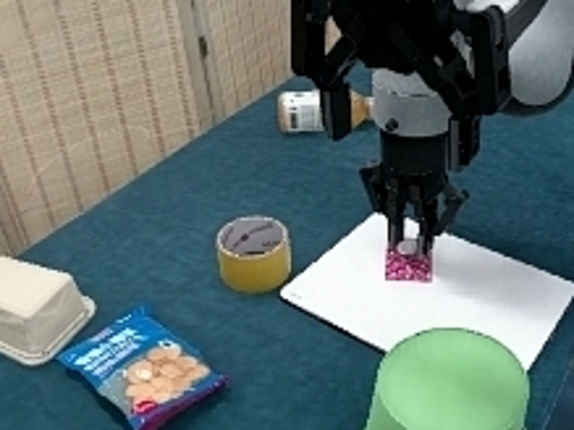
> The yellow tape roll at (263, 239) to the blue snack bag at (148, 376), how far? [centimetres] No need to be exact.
26
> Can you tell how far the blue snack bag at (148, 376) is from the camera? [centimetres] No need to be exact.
62
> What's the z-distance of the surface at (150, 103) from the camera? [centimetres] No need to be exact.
122
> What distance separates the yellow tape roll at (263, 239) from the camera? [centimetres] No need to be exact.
82
